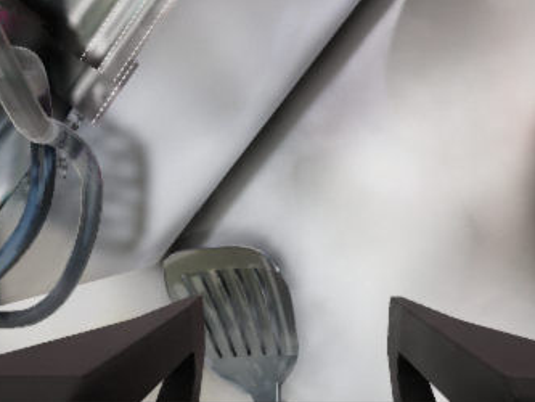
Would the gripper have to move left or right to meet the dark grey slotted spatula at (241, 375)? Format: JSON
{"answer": "left"}
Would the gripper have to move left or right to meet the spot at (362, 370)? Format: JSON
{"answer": "right"}
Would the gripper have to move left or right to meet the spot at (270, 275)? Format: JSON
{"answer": "left"}
